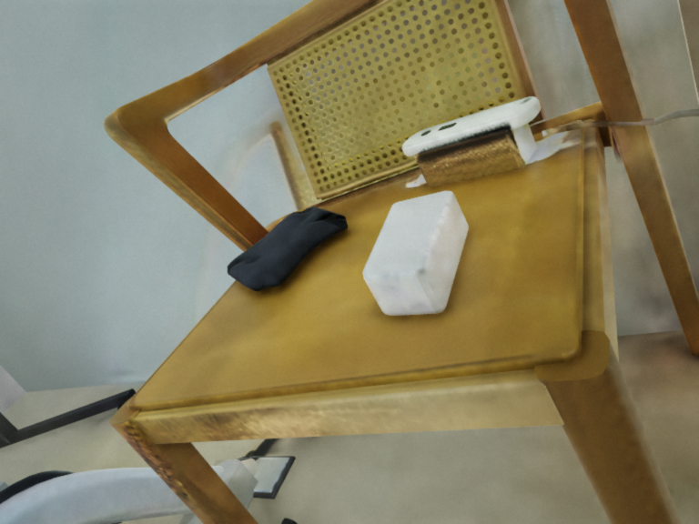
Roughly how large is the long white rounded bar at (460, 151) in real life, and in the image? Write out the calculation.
Actual size ≈ 13.0 cm
Edges: (418, 165), (531, 130)
Size in the image = √((531 - 418)² + (165 - 130)²) = 118 px
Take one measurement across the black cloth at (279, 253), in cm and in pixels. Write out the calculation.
Actual size ≈ 14.8 cm
Edges: (242, 284), (331, 212)
Size in the image = √((331 - 242)² + (284 - 212)²) = 114 px
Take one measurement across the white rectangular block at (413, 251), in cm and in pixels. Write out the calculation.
Actual size ≈ 7.2 cm
Edges: (376, 240), (458, 264)
Size in the image = √((458 - 376)² + (264 - 240)²) = 85 px
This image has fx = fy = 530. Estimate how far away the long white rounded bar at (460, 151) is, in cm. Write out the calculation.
Depth = focal length · actual size / size in the image = 530 · 13.0 / 118 = 58.4 cm
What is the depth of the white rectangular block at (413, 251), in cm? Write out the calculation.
Depth = focal length · actual size / size in the image = 530 · 7.2 / 85 = 44.9 cm
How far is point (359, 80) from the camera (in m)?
0.719
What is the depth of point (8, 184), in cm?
139.2
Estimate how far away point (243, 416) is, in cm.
43.7
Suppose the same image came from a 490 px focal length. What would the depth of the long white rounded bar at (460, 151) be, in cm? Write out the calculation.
Depth = focal length · actual size / size in the image = 490 · 13.0 / 118 = 54.0 cm
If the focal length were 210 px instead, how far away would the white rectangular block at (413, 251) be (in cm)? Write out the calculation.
Depth = focal length · actual size / size in the image = 210 · 7.2 / 85 = 17.8 cm
